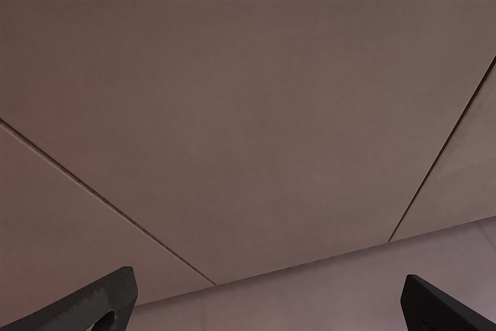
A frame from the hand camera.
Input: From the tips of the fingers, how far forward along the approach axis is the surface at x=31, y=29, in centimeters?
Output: 10.8cm.
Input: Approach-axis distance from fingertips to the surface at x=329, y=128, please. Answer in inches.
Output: 8.4in.
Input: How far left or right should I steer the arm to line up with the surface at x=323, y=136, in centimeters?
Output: 5.1cm right.
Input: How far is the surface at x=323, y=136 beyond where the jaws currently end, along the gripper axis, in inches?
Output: 8.6in.
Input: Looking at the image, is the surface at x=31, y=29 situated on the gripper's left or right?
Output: Left.
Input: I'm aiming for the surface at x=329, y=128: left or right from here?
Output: Right.
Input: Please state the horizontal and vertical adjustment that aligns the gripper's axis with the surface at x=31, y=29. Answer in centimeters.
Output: 14.6cm left, 9.1cm up.
